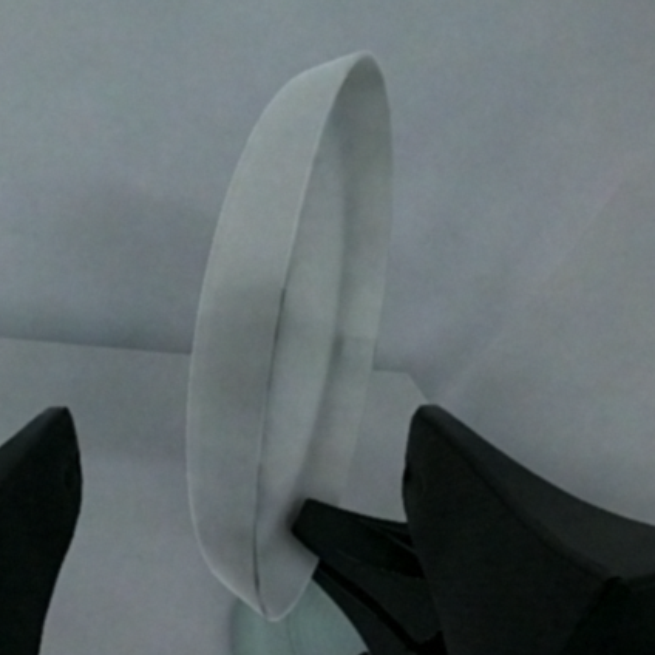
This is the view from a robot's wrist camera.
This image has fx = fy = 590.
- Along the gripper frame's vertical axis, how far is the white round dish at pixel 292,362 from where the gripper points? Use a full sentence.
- The up/down offset of the white round dish at pixel 292,362 from the tool axis, in the gripper's frame, is 2.0 cm down.
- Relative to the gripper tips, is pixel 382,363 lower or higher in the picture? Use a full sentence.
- In the picture, pixel 382,363 appears higher than the gripper tips.
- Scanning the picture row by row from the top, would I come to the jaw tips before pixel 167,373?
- No.
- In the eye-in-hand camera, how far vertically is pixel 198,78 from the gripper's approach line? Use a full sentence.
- To line the gripper up with pixel 198,78 in its own frame, it must move 7.6 cm up.
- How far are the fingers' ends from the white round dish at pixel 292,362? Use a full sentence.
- The straight-line distance between the gripper tips and the white round dish at pixel 292,362 is 8.4 cm.
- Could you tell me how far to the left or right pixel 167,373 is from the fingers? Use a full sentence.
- To line the gripper up with pixel 167,373, it needs to move 6.4 cm to the left.
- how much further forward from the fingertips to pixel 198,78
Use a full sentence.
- Only counting the approach direction, pixel 198,78 is forward of the fingertip plane by 32.3 cm.
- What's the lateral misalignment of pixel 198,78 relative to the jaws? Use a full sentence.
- The horizontal offset in the image from the tool tip to pixel 198,78 is 2.5 cm to the left.
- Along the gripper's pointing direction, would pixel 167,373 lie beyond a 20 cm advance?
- yes
